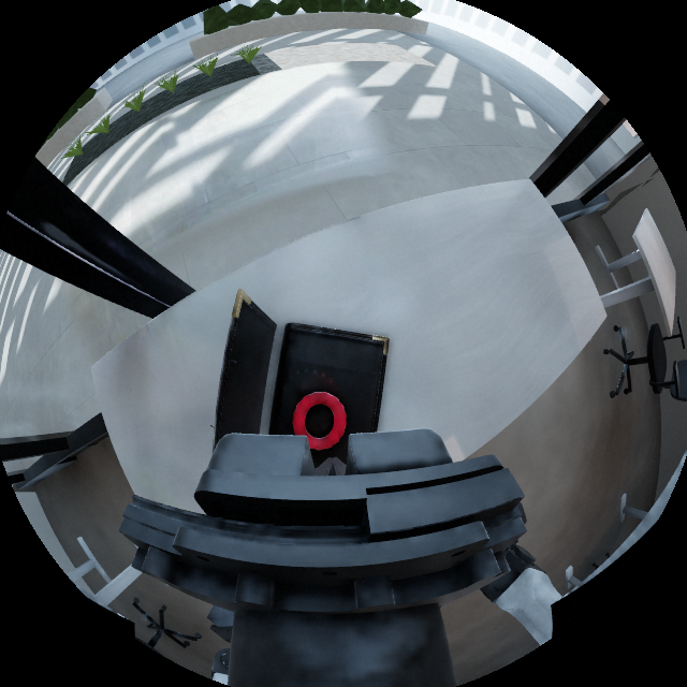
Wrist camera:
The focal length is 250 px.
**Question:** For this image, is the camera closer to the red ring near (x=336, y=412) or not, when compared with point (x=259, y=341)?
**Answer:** nope

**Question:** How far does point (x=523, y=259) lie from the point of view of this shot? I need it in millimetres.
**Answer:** approx. 409 millimetres

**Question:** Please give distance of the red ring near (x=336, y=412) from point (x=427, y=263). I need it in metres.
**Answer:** approx. 0.282 metres

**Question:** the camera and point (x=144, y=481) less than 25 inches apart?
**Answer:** yep

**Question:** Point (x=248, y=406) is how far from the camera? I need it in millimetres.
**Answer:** approx. 265 millimetres

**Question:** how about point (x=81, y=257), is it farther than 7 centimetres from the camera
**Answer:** yep

